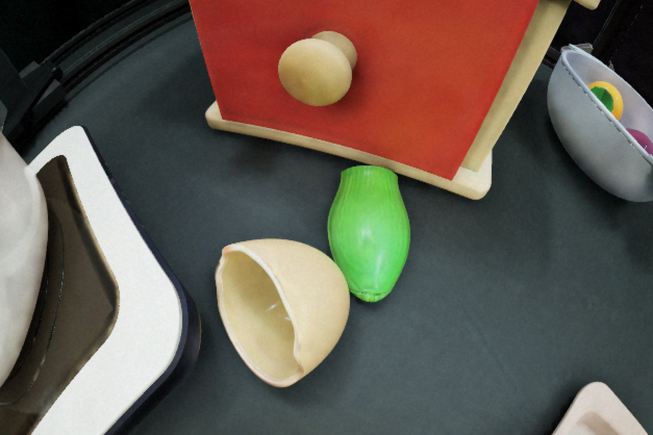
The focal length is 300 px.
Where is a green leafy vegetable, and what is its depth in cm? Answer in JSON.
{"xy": [376, 218], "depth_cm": 11.1}
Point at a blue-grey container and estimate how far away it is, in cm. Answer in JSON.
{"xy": [645, 182], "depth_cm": 9.8}
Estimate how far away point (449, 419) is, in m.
0.093
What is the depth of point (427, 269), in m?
0.116
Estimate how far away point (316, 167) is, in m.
0.134
